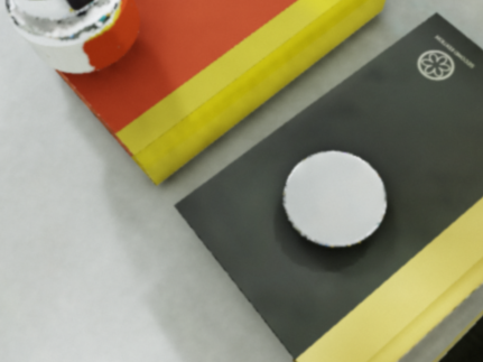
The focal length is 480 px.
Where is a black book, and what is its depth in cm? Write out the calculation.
Pixel: (403, 107)
Edges: (308, 105), (476, 289)
Apparent size = sqrt((476 - 308)^2 + (289 - 105)^2) = 249 px
Real size ≈ 15.9 cm
Depth = focal length * real size / apparent size = 480 * 15.9 / 249 = 30.7 cm
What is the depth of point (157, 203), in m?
0.364
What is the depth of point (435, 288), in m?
0.288
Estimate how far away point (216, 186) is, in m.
0.318
